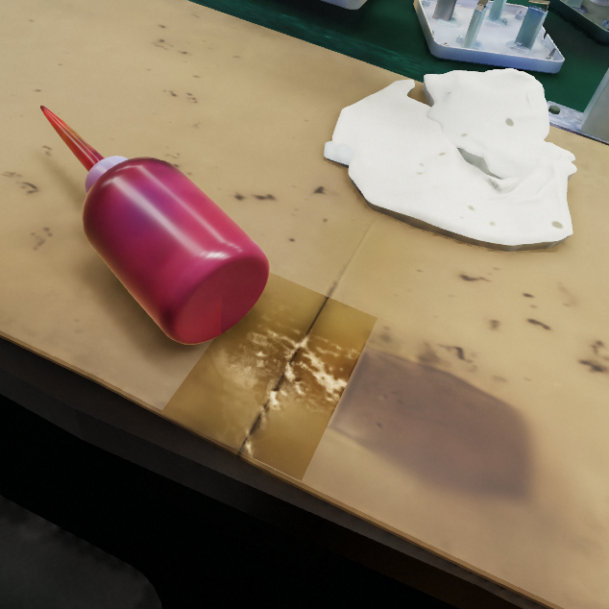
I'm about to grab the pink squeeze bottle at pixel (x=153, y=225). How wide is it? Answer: 0.062 m
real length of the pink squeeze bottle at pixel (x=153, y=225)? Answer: 0.118 m
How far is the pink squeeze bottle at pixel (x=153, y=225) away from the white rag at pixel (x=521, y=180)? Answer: 0.282 m
